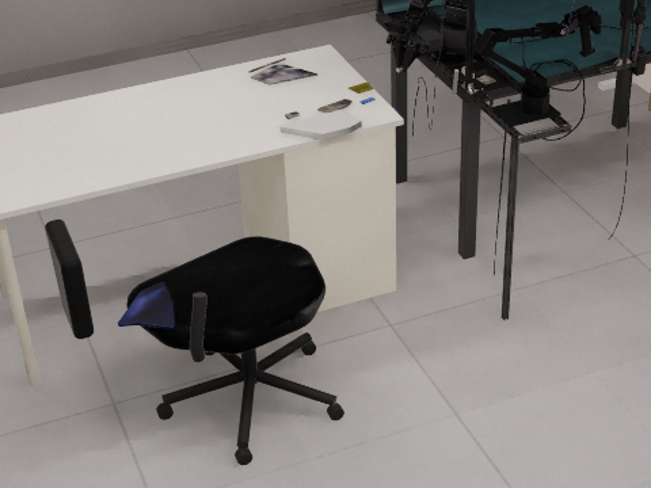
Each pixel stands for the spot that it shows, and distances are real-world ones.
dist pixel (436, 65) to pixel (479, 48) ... 0.52m
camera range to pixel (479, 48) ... 3.79m
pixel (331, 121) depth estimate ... 4.03m
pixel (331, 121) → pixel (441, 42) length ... 0.51m
